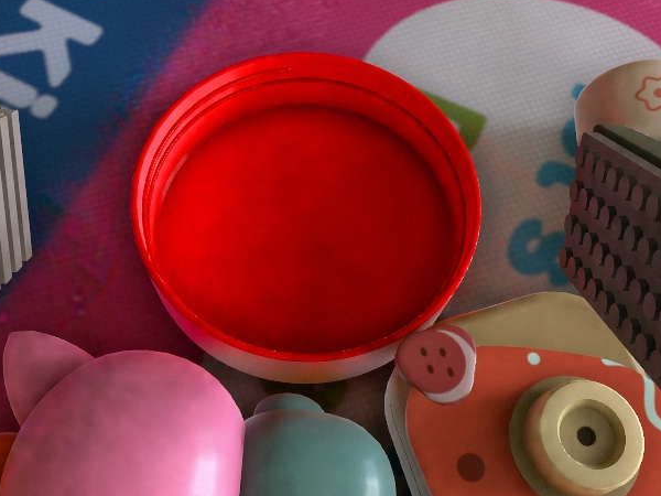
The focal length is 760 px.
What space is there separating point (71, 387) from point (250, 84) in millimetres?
76

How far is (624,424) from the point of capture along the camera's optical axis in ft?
0.380

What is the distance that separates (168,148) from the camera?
0.497 ft

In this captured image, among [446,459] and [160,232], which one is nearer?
[446,459]

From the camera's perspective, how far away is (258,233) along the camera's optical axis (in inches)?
6.08

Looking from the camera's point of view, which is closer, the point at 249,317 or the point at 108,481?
the point at 108,481

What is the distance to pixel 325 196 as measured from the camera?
15.9 centimetres

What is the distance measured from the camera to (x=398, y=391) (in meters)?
0.126

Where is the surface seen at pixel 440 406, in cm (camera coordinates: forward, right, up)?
(12.2, 1.7, -2.5)

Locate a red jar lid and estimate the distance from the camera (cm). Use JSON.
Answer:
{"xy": [329, 275], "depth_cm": 15.2}

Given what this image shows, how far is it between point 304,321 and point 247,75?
5.1 centimetres

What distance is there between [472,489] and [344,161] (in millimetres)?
74

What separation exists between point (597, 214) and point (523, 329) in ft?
0.111

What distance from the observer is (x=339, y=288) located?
15.0cm

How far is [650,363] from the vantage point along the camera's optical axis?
85 mm

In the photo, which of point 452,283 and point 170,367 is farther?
point 452,283

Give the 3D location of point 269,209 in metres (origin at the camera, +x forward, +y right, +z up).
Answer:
(0.157, -0.013, 0.008)

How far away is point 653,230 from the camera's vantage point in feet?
0.288
